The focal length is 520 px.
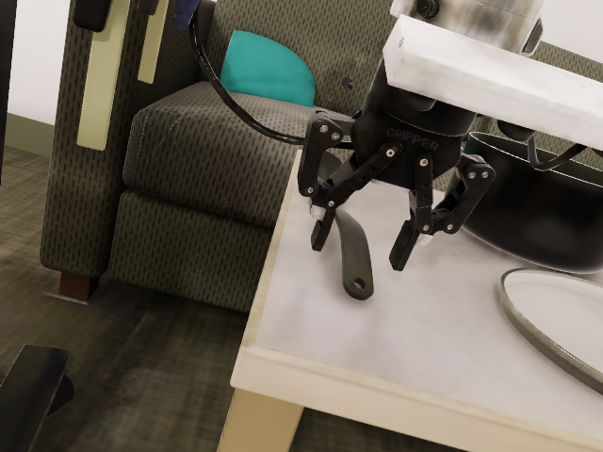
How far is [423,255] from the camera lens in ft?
1.74

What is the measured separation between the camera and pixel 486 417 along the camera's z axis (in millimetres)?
307

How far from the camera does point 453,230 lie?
1.304ft

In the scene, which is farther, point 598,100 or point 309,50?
point 309,50

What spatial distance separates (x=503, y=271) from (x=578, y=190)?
0.12 metres

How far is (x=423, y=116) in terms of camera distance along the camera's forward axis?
1.074 feet

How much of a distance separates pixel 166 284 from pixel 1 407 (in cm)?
38.6

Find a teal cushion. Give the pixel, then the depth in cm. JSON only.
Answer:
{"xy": [247, 72], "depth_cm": 116.0}

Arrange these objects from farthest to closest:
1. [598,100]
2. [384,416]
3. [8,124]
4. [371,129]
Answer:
[8,124] → [371,129] → [384,416] → [598,100]

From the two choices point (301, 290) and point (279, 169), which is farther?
point (279, 169)

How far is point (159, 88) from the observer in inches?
40.39

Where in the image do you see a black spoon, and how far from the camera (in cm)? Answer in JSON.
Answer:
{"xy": [354, 251], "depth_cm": 42.7}

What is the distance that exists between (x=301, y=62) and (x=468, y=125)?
40.17 inches

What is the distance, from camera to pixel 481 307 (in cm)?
45.1

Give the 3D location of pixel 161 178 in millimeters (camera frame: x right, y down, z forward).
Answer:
(-247, -84, 909)

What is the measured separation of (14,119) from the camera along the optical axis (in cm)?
165.0

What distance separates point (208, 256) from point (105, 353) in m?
0.25

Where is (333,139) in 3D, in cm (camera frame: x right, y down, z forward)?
(2.2, -6.0, 35.7)

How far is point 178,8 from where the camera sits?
1.066 ft
